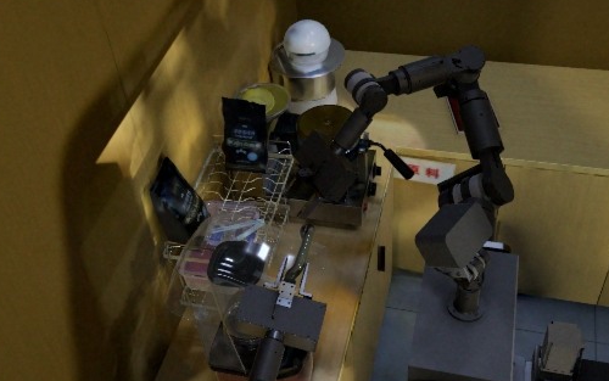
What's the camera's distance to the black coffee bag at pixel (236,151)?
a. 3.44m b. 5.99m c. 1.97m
c
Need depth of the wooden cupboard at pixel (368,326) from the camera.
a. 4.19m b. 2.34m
b
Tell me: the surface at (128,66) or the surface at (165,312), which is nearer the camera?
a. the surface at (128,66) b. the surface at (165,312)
a
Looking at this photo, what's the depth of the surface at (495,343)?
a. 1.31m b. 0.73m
a
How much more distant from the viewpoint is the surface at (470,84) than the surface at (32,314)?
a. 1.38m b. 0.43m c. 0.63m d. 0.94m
b
